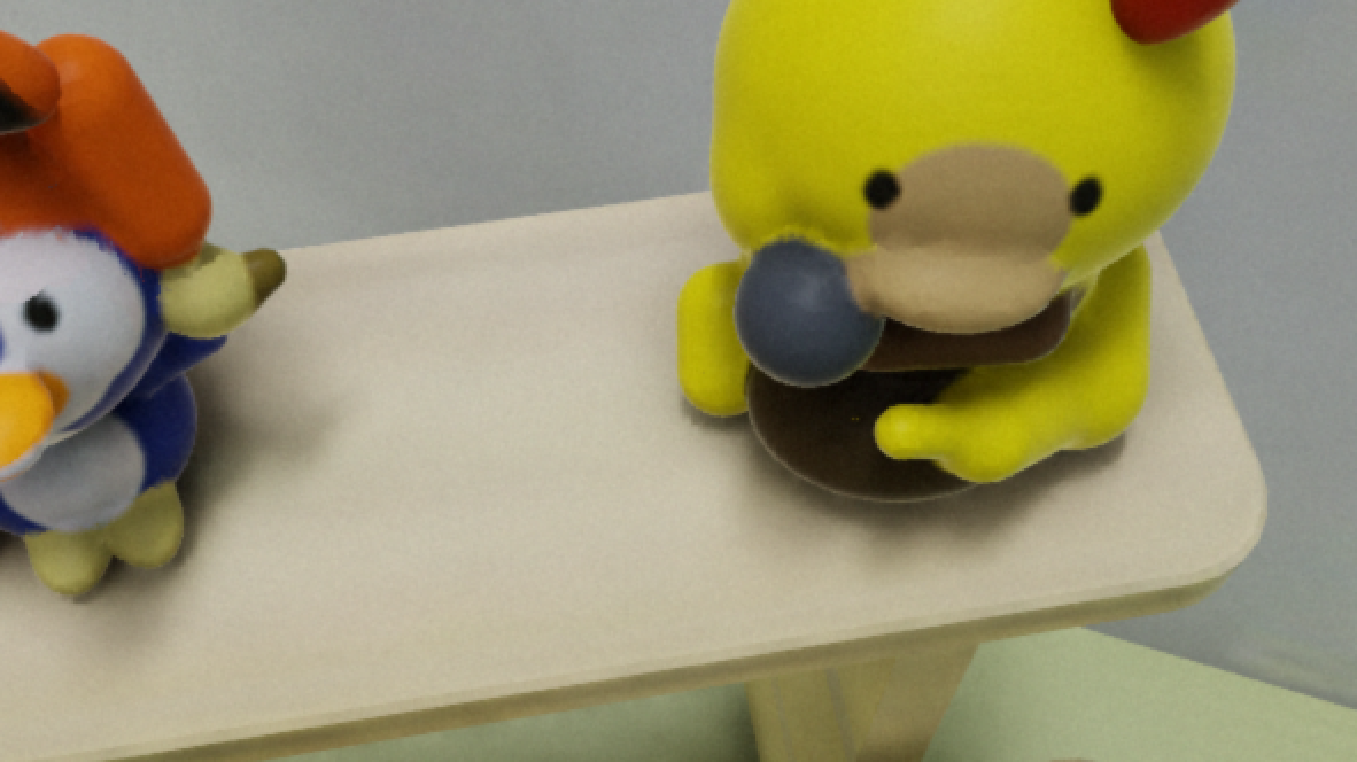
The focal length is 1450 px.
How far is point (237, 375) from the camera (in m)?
0.142
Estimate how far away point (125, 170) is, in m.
0.103
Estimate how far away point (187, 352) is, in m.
0.120
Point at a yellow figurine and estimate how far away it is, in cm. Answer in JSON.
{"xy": [960, 24], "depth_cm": 9.5}
